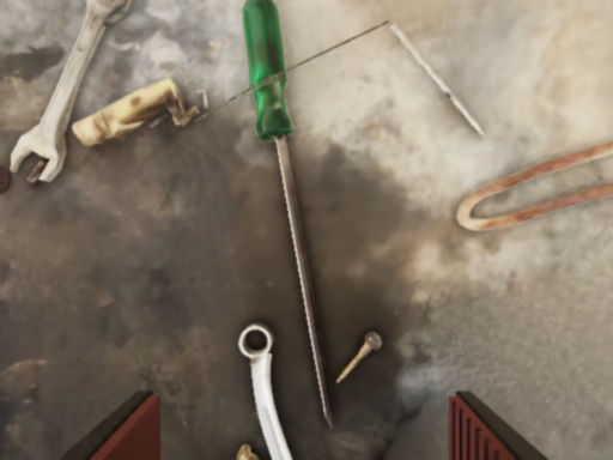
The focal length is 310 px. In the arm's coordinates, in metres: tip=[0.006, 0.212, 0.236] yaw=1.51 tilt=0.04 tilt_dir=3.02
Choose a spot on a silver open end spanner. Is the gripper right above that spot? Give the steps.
Silver open end spanner: at (108, 11)
Spot straight below the gripper: (305, 312)
Offset right in the image ≈ -0.160 m
Offset up in the image ≈ 0.244 m
Image right, in the arm's axes = (cos(yaw), sin(yaw)) = (cos(1.51), sin(1.51)) = (0.061, 0.998)
Image up, in the arm's axes = (-sin(yaw), cos(yaw)) = (-0.998, 0.061)
Move = offset right × image right + offset up × image up = -0.160 × (0.061, 0.998) + 0.244 × (-0.998, 0.061) = (-0.253, -0.145) m
New position = tip + move = (0.006, 0.212) + (-0.253, -0.145) = (-0.247, 0.067) m
Length of the move = √((-0.253)² + (-0.145)²) = 0.292 m
Lined up (within 0.02 m)? 0.292 ≥ 0.02, so no
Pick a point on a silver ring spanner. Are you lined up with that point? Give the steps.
Silver ring spanner: at (260, 377)
Spot straight below the gripper: (305, 312)
Offset right in the image ≈ -0.033 m
Offset up in the image ≈ -0.045 m
Image right, in the arm's axes = (cos(yaw), sin(yaw)) = (cos(1.51), sin(1.51)) = (0.061, 0.998)
Image up, in the arm's axes = (-sin(yaw), cos(yaw)) = (-0.998, 0.061)
Move = offset right × image right + offset up × image up = -0.033 × (0.061, 0.998) + (-0.045) × (-0.998, 0.061) = (0.043, -0.036) m
New position = tip + move = (0.006, 0.212) + (0.043, -0.036) = (0.049, 0.176) m
Length of the move = √(0.043² + (-0.036)²) = 0.056 m
Lined up (within 0.02 m)? 0.056 ≥ 0.02, so no
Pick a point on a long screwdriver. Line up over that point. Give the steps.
Long screwdriver: at (273, 104)
Spot straight below the gripper: (305, 312)
Offset right in the image ≈ -0.024 m
Offset up in the image ≈ 0.159 m
Image right, in the arm's axes = (cos(yaw), sin(yaw)) = (cos(1.51), sin(1.51)) = (0.061, 0.998)
Image up, in the arm's axes = (-sin(yaw), cos(yaw)) = (-0.998, 0.061)
Move = offset right × image right + offset up × image up = -0.024 × (0.061, 0.998) + 0.159 × (-0.998, 0.061) = (-0.160, -0.014) m
New position = tip + move = (0.006, 0.212) + (-0.160, -0.014) = (-0.154, 0.198) m
Length of the move = √((-0.160)² + (-0.014)²) = 0.161 m
Lined up before moving (within 0.02 m)? 0.161 ≥ 0.02, so no
